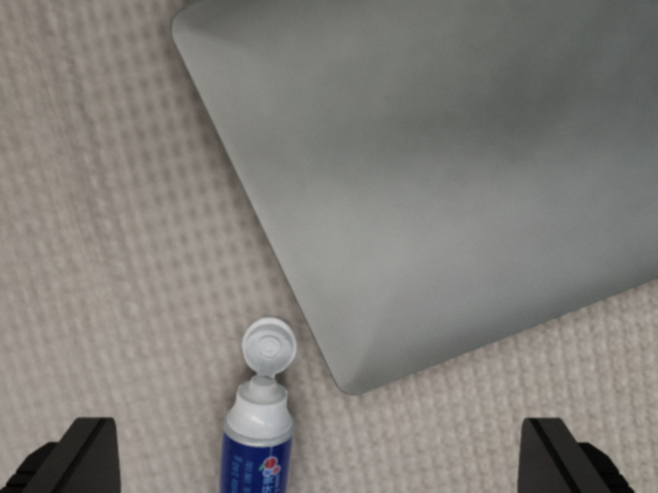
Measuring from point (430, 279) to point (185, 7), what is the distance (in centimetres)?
17.7

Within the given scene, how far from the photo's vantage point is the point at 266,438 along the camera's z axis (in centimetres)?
34.2

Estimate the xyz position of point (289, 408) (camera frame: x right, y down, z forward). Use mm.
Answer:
(-22, 91, 381)

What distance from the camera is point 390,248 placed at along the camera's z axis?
0.342m

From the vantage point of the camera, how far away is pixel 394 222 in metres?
0.338

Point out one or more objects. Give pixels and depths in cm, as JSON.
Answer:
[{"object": "toothpaste tube", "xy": [255, 409], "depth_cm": 34.1}]

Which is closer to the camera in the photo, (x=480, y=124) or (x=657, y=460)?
(x=480, y=124)

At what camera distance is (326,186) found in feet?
1.096

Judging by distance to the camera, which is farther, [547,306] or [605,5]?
[547,306]

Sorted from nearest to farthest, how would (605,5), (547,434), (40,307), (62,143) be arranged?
(547,434) < (605,5) < (62,143) < (40,307)

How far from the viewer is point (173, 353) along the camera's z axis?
37.4cm

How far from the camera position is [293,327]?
14.53 inches

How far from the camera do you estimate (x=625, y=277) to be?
34.6 cm

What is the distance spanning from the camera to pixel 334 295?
34.9cm

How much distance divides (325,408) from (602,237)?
0.173 m

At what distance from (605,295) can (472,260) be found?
72 mm

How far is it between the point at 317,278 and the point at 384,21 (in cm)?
12.9

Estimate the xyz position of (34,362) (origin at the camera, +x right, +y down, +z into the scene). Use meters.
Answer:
(-0.163, 0.064, 0.376)
